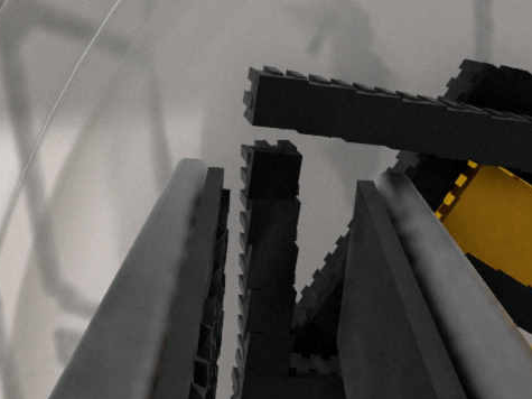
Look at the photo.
Prompt: How much distance separates the camera from the point at [476, 223]?
Response: 0.099 m.

Prompt: How far does the TCP still need to travel forward to reach the level of the point at [466, 176]?
Response: 0.012 m.

Prompt: Is the point at [476, 223] rightward of where the gripper currently is?
Response: Yes.

Prompt: How far should I advance the hand so its fingertips are level with the point at [498, 205]?
Response: 0.011 m.

Prompt: Relative to the gripper, how far over to the left or right is the point at [466, 176]?
Response: 0.026 m to the right.

Prompt: How far is the point at [466, 176] displaced vertically from the end effector's aim, in the end effector frame?
Response: 0.008 m up.

